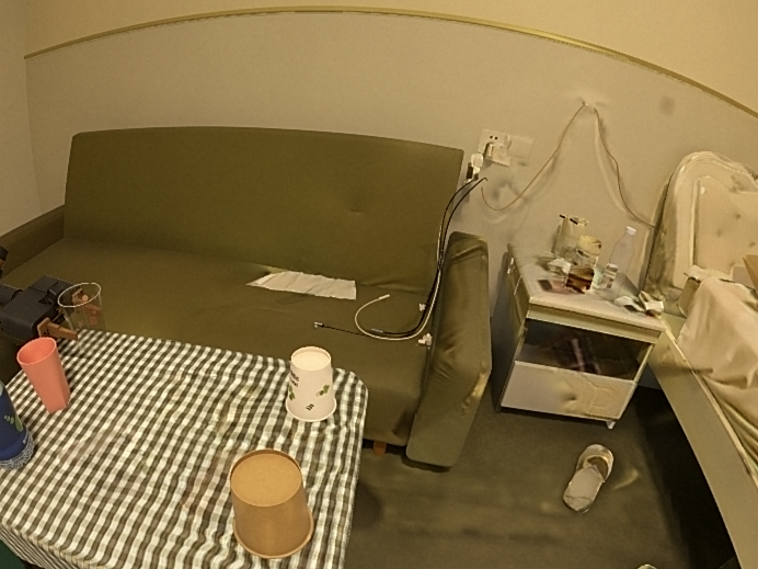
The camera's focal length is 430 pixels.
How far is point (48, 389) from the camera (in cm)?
49.0
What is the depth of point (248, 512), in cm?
36.9
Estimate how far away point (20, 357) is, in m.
0.47
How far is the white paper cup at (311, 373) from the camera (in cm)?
59.1
